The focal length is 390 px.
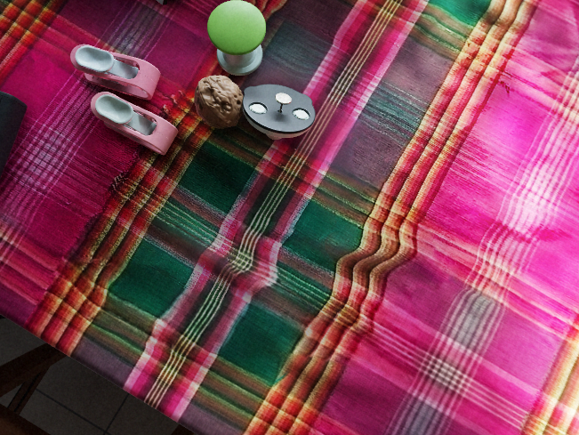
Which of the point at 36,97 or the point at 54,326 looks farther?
the point at 36,97

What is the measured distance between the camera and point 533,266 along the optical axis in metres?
0.259

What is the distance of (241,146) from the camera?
259 millimetres

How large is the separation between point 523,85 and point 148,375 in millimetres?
313

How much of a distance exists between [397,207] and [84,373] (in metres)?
0.956

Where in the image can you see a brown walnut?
[212,94]

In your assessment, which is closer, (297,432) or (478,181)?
(297,432)

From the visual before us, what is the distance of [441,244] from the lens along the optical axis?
0.844 ft

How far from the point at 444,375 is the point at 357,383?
0.055 m

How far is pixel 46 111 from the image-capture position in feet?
0.834

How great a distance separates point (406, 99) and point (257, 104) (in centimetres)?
10.3

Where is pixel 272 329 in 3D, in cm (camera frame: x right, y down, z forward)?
(-1.1, 7.0, 24.2)

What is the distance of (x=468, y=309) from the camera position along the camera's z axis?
25.2 centimetres

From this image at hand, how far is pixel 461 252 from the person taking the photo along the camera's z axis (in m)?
0.257

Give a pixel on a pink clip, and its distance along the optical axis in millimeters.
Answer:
[112,75], 244 millimeters

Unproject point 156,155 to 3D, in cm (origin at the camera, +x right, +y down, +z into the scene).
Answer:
(-8.8, -4.1, 25.4)

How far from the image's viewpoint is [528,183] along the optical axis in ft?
0.876

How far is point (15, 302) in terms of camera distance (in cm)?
23.5

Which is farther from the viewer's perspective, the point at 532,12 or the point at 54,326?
the point at 532,12
